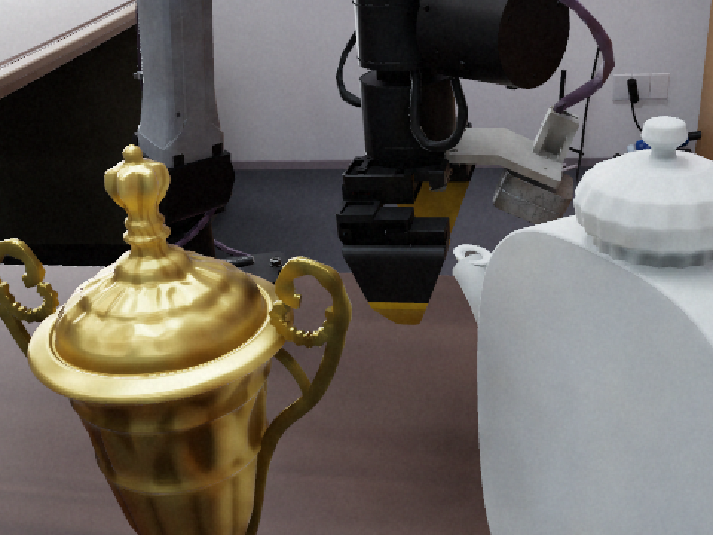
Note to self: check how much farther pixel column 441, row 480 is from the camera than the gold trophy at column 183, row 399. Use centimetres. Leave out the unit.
32.0
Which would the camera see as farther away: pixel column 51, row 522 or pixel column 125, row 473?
pixel column 51, row 522
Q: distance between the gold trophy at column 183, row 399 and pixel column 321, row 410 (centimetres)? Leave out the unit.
40.8
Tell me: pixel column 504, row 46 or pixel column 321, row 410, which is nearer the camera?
pixel column 504, row 46
